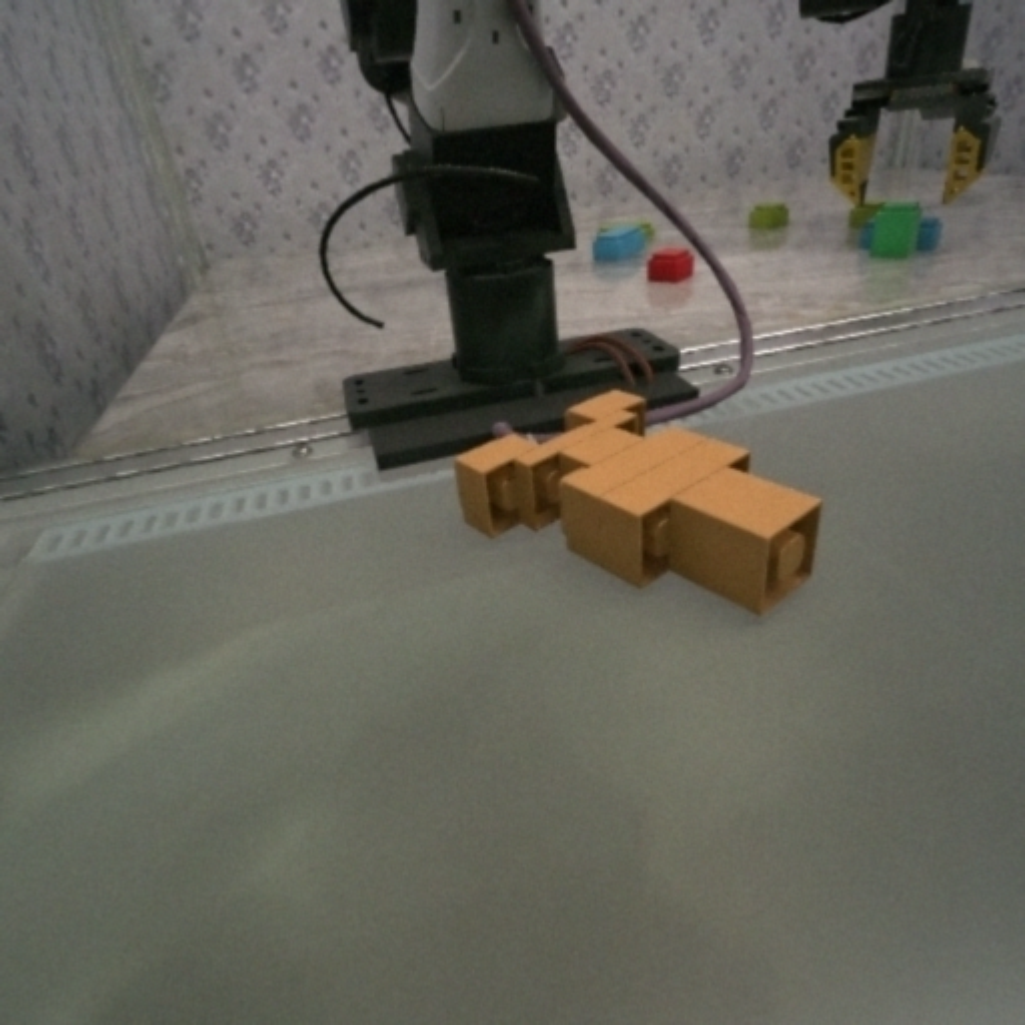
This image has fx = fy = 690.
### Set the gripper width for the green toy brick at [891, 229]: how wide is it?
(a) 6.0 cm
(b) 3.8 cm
(b)

